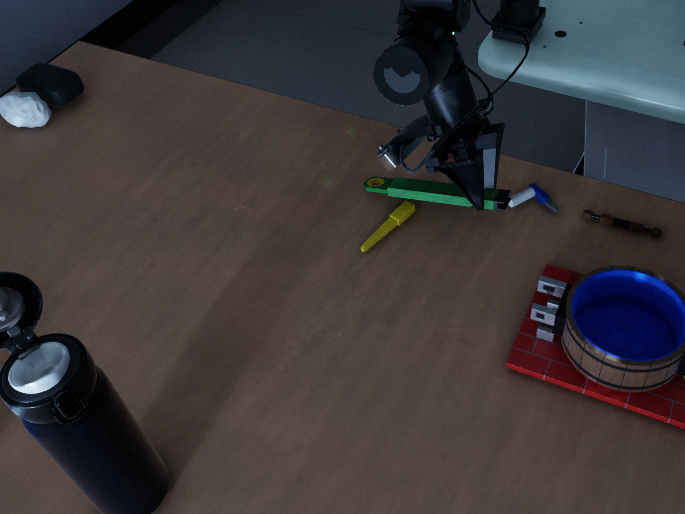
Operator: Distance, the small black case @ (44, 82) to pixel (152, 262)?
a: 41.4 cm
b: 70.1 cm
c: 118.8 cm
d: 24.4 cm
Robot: a
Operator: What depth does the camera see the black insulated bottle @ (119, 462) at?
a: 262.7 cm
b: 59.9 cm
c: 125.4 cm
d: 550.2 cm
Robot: b
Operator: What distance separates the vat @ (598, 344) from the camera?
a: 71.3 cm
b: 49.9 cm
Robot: a
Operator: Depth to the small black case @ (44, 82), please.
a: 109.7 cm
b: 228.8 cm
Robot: a
